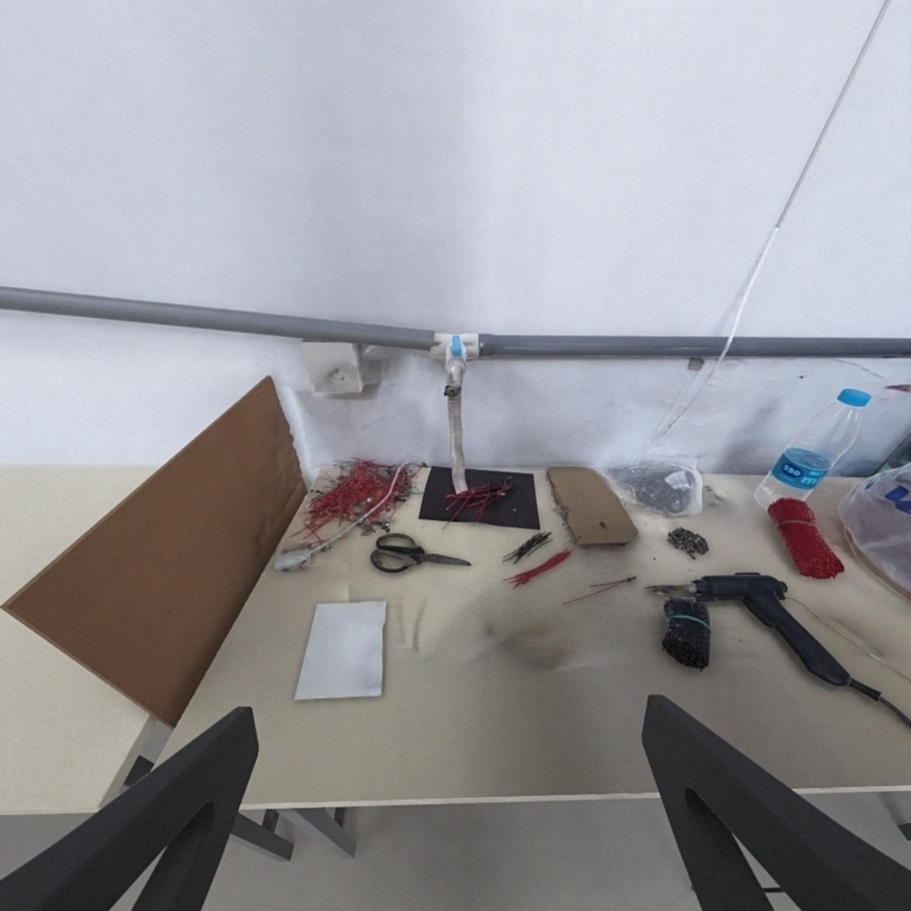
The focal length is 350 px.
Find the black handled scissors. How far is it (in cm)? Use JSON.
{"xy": [422, 558], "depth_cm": 53.3}
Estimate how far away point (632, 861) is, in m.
0.79
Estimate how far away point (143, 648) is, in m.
0.36
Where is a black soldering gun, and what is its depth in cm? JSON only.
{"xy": [709, 589], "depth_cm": 48.5}
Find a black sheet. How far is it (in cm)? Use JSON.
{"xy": [512, 515], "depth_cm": 61.4}
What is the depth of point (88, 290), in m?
0.52
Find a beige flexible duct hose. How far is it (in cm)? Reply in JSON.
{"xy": [456, 476], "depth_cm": 51.3}
